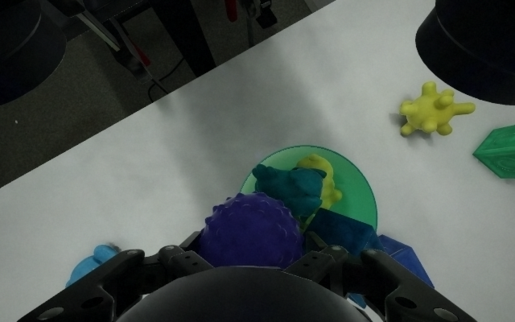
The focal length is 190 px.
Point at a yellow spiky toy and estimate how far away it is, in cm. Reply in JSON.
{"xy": [426, 109], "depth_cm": 24.4}
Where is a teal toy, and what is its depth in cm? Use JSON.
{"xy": [304, 187], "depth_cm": 16.8}
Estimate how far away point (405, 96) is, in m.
0.295
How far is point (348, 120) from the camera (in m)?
0.292
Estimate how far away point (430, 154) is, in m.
0.287
